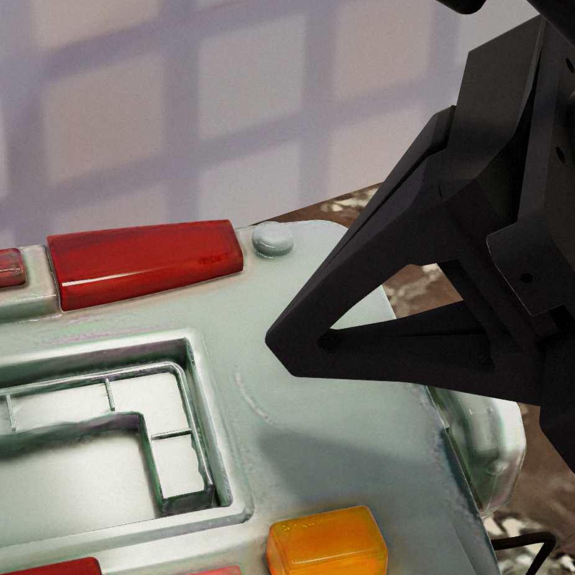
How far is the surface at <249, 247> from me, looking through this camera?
It's roughly 42.5cm from the lens.
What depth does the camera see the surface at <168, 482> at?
It's about 37.3cm away.
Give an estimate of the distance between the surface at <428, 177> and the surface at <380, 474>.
Looks like 10.0cm.
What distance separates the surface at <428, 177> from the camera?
Approximately 31.2cm.
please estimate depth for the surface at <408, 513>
The camera is 37.1cm from the surface at <408, 513>.
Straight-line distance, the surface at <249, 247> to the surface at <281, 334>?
Around 6.8cm, point to point.
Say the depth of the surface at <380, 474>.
37.7cm.
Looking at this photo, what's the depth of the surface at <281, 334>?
Its depth is about 36.1cm.
